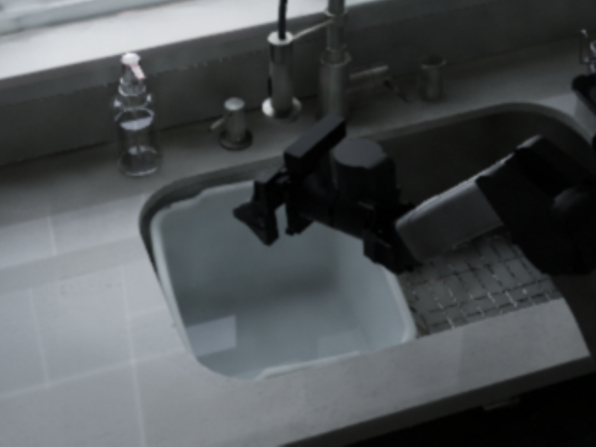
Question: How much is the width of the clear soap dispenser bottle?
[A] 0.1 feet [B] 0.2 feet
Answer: [B] 0.2 feet

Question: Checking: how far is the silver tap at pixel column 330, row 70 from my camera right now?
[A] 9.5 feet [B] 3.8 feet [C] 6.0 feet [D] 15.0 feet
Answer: [C] 6.0 feet

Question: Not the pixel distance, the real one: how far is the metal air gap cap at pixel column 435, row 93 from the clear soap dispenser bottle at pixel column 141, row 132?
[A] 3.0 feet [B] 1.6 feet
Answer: [B] 1.6 feet

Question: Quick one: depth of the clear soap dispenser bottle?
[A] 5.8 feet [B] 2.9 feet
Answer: [A] 5.8 feet

